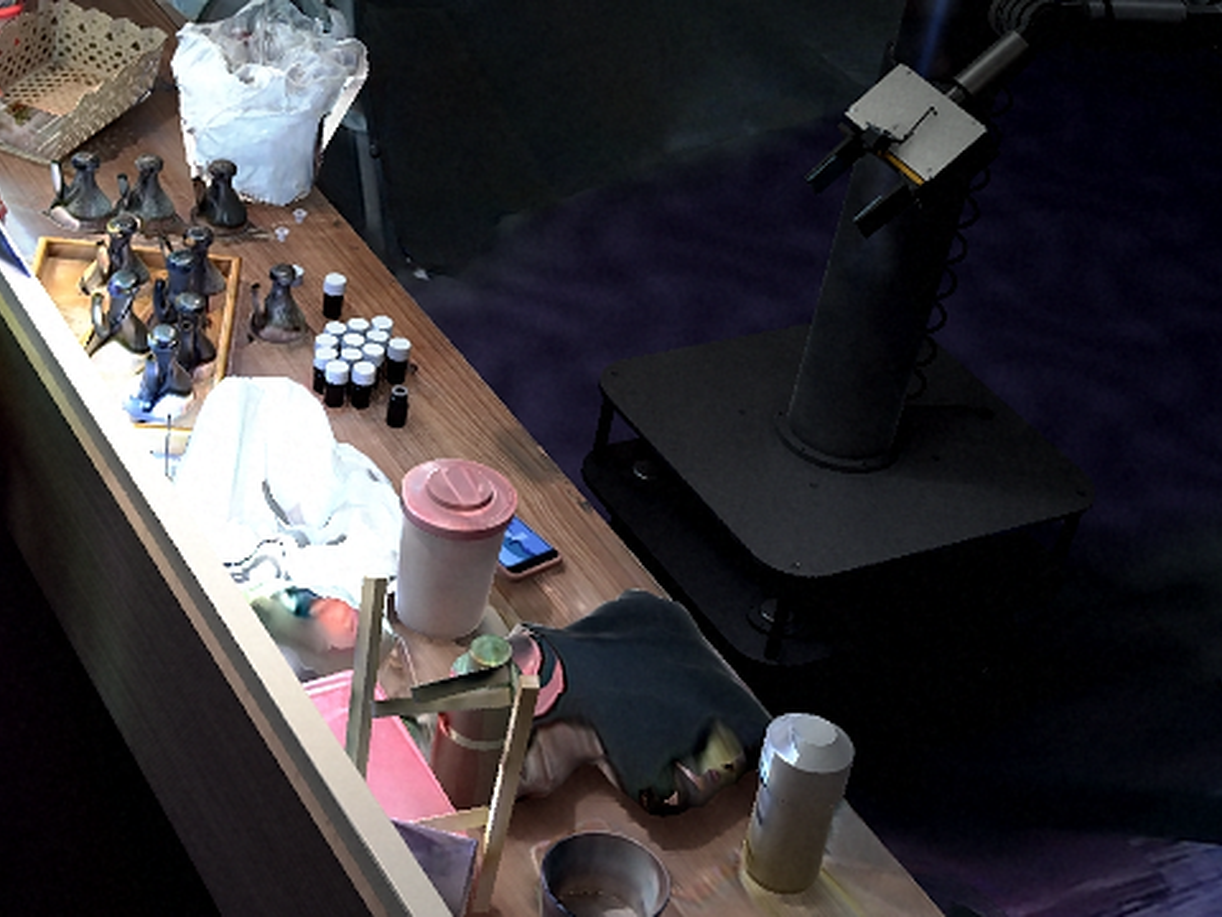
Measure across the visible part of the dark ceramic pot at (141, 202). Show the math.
Real size ≈ 9.6 cm
Edge pixels: (145, 152), (145, 228)
Apparent size = 228 - 152 = 76 px
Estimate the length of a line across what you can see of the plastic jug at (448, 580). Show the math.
Real size ≈ 9.6 cm
Edge pixels: (397, 573), (490, 587)
Apparent size = sqrt((490 - 397)^2 + (587 - 573)^2) = 94 px
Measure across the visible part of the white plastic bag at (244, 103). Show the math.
Real size ≈ 24.0 cm
Edge pixels: (180, 103), (351, 103)
Apparent size = 351 - 180 = 171 px
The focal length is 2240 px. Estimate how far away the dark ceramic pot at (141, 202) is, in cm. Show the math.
Depth = focal length * real size / apparent size = 2240 * 9.6 / 76 = 282.9 cm
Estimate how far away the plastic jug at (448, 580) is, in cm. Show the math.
Depth = focal length * real size / apparent size = 2240 * 9.6 / 94 = 228.8 cm
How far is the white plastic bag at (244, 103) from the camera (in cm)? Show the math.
Depth = focal length * real size / apparent size = 2240 * 24.0 / 171 = 314.4 cm
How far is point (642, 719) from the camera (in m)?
2.15
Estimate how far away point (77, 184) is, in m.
2.84
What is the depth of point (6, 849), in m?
2.73
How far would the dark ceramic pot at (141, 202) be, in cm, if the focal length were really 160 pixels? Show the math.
Depth = focal length * real size / apparent size = 160 * 9.6 / 76 = 20.2 cm
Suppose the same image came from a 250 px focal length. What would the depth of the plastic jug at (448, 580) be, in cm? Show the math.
Depth = focal length * real size / apparent size = 250 * 9.6 / 94 = 25.5 cm
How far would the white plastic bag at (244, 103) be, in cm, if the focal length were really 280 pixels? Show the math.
Depth = focal length * real size / apparent size = 280 * 24.0 / 171 = 39.3 cm
